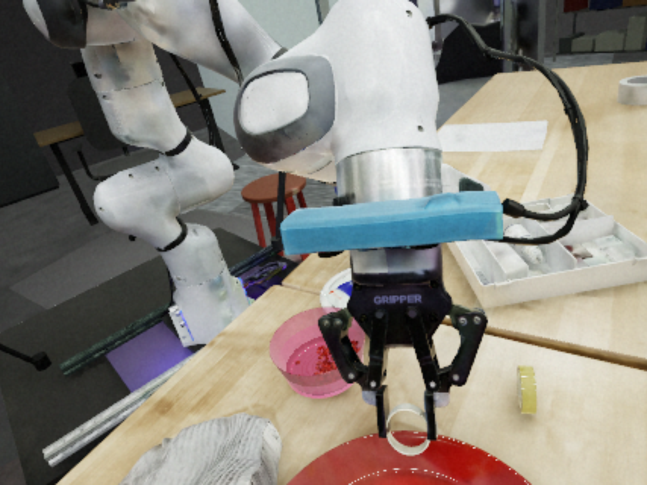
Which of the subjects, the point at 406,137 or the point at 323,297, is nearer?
the point at 406,137

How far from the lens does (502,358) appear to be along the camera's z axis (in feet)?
1.63

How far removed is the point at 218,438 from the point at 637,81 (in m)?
1.38

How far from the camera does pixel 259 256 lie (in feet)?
4.04

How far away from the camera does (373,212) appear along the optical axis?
0.27 metres

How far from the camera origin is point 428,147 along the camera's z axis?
1.062ft

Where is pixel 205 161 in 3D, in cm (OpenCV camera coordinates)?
(-21.6, -14.9, 79.7)

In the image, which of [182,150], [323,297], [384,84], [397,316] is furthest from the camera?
[182,150]

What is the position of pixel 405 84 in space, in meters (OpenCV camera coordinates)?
(0.060, -0.116, 0.316)

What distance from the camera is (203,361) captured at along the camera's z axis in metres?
0.59

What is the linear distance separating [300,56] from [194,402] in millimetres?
415

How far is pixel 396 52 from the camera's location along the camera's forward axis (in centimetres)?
31.7

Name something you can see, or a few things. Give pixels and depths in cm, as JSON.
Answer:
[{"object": "pink bowl", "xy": [297, 344], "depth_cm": 56.6}, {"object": "white compartment tray", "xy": [509, 287], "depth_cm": 55.5}, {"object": "white paper sheet", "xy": [526, 132], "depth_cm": 111.2}]

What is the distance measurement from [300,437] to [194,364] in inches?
8.07

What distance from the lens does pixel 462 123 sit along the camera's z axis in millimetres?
1287

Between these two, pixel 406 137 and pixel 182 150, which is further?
pixel 182 150

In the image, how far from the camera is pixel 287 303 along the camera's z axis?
0.67 meters

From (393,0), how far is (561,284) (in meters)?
0.42
